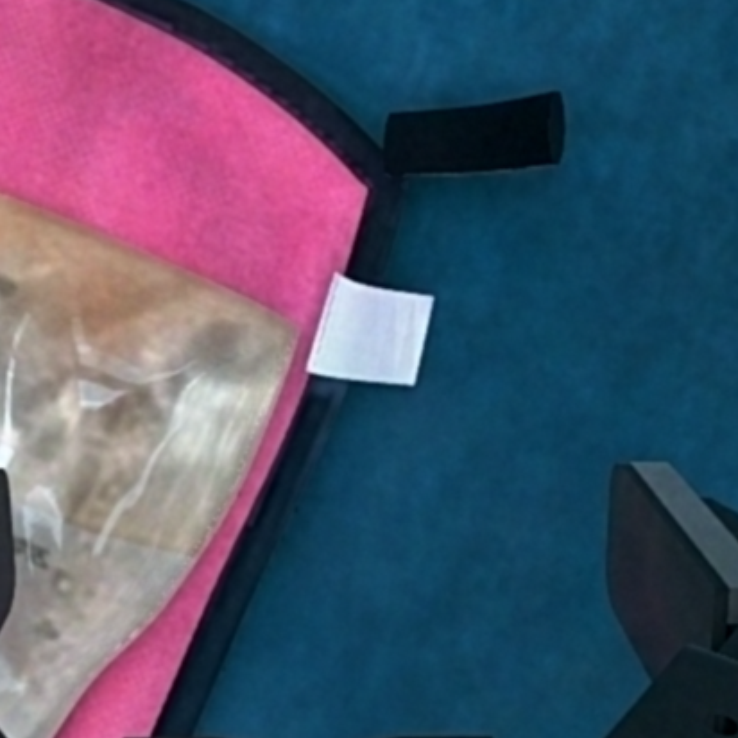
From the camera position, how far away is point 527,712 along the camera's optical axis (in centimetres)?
21.6

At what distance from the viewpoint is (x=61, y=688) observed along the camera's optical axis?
0.627 ft

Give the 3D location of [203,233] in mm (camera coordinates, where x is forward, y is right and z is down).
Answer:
(198, -33, -27)

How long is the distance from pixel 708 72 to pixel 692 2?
0.049 feet

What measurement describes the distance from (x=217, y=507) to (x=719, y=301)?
109 millimetres

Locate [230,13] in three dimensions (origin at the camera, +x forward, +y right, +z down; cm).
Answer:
(20.1, -2.8, -7.3)

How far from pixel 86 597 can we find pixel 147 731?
0.037 meters

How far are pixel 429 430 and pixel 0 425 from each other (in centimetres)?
8.4

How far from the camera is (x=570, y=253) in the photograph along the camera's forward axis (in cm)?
20.9

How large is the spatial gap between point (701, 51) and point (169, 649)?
16.1cm

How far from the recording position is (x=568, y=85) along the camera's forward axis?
0.207m

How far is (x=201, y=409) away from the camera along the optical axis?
0.186m

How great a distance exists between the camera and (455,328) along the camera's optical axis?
0.209 metres

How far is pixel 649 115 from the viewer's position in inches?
8.20

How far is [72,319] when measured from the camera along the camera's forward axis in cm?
18.2

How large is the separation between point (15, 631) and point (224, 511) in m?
0.043

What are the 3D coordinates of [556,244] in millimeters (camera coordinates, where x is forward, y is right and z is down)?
(209, 38, -26)

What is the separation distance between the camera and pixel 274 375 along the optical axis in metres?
0.197
